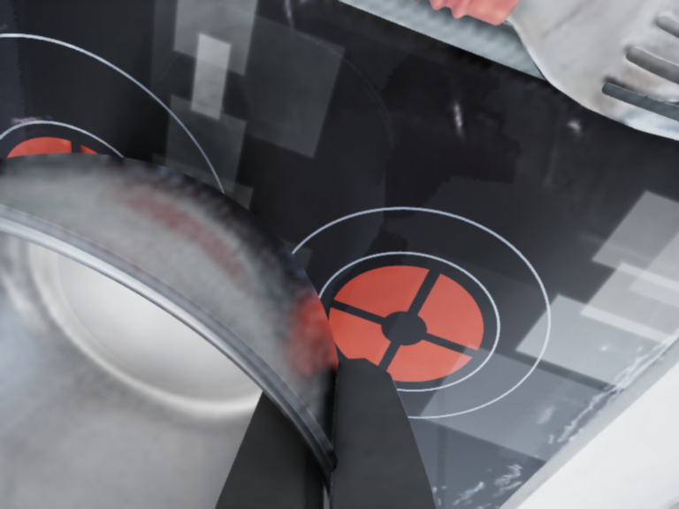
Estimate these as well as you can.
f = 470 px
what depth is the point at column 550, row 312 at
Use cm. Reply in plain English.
In camera coordinates, the point at column 550, row 312 has a depth of 14.1 centimeters.
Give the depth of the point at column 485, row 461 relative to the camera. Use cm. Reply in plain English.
The camera sees the point at column 485, row 461 at a depth of 18.7 centimeters.
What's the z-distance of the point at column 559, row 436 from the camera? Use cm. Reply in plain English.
From the lens, the point at column 559, row 436 is about 17.1 centimeters away.
